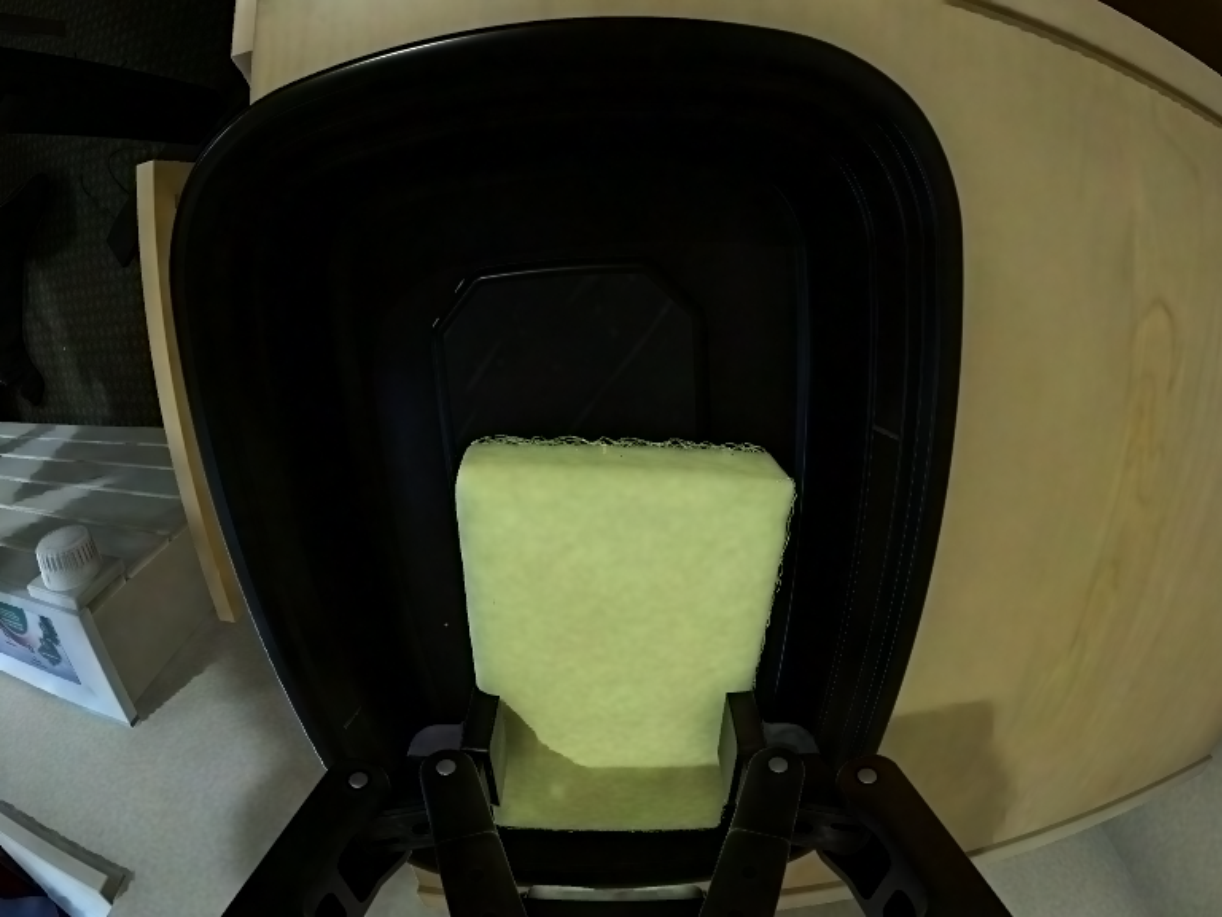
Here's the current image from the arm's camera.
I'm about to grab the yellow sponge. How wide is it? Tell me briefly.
6.6 cm wide.

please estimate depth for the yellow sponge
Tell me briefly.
Looks like 12.9 cm.

